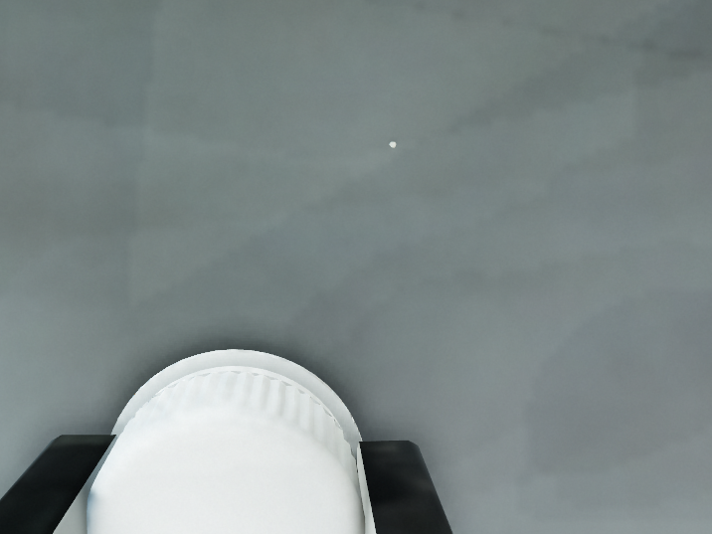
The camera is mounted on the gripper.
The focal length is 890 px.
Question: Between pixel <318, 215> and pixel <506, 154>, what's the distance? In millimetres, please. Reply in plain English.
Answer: Pixel <318, 215> and pixel <506, 154> are 23 millimetres apart.

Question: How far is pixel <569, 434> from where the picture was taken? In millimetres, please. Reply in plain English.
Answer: The distance from the camera to pixel <569, 434> comes out to 108 millimetres.

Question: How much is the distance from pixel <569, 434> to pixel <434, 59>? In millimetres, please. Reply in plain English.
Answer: A straight line from pixel <569, 434> to pixel <434, 59> would be 47 millimetres long.

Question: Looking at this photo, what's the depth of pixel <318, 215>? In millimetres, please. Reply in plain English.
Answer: The depth at pixel <318, 215> is 103 millimetres.

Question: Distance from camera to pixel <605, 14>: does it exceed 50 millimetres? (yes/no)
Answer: yes

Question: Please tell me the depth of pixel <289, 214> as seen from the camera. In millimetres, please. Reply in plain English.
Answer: The depth of pixel <289, 214> is 103 millimetres.

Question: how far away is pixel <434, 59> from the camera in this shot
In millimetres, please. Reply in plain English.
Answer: Pixel <434, 59> is at a depth of 102 millimetres.

